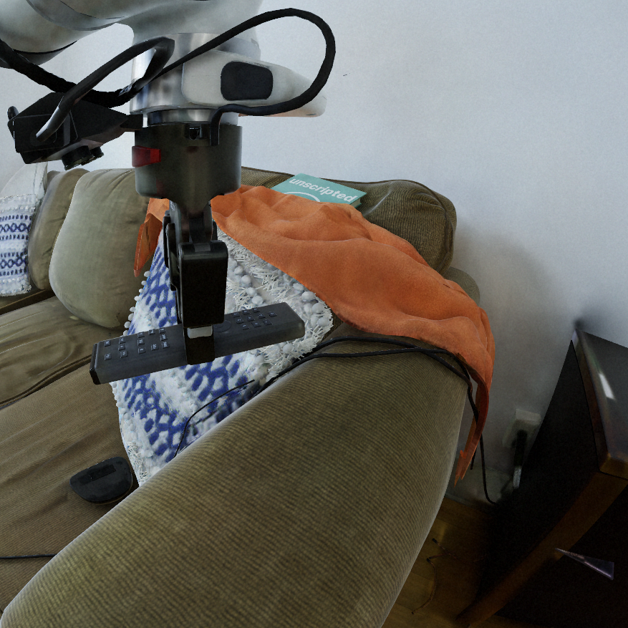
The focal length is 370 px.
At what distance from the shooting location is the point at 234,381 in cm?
46.2

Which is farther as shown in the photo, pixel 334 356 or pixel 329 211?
pixel 329 211

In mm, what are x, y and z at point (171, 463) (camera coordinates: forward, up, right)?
(300, -137, -129)

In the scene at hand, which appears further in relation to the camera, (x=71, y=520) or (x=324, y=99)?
(x=71, y=520)

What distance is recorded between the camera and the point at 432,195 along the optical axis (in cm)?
62.3

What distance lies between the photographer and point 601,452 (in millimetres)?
384

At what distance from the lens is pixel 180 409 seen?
0.502 metres

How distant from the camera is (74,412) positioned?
63.3 cm

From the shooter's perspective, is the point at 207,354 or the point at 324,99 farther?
the point at 207,354

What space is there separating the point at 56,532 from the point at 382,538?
472mm

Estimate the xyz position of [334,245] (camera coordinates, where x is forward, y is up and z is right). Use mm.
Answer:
(435, 82, 25)

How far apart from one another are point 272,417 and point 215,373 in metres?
0.187

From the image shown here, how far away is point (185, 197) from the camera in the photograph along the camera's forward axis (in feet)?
0.682

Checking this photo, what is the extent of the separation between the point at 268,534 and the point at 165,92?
287 millimetres

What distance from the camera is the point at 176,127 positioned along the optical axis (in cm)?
18.8

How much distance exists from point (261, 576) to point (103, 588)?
0.342 feet

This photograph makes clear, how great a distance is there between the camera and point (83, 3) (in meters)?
0.103

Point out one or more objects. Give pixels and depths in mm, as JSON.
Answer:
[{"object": "black remote control", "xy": [136, 348], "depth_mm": 265}, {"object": "orange blanket", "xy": [382, 281], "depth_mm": 450}, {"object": "thin black cable", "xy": [318, 355], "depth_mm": 395}]
